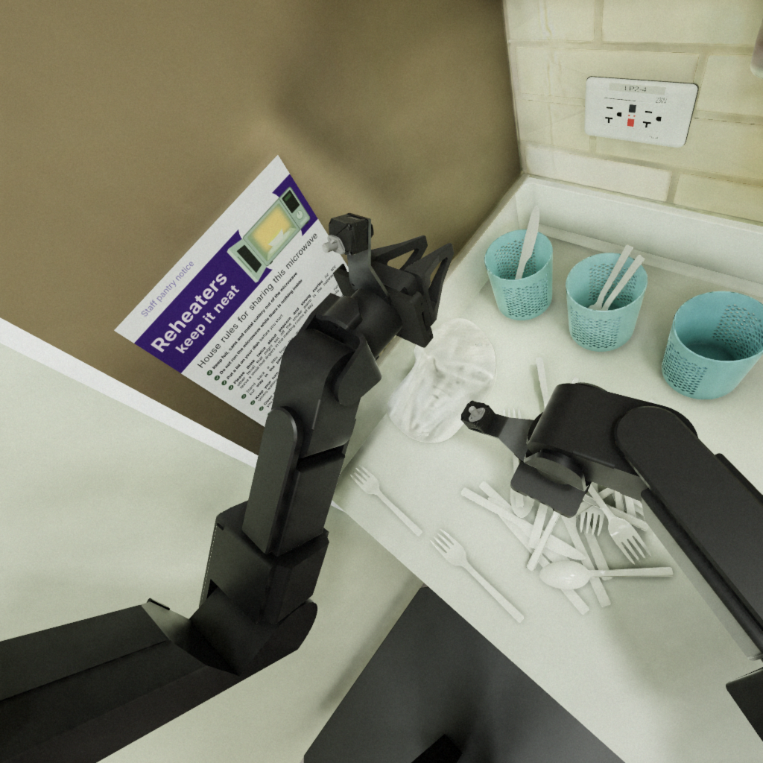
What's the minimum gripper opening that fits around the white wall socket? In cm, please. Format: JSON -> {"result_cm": 7.0}
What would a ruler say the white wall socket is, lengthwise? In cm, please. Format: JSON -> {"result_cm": 11.7}
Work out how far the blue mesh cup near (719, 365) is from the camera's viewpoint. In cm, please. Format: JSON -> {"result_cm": 47.6}
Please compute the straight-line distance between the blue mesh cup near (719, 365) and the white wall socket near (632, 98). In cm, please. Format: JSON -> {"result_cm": 31.3}
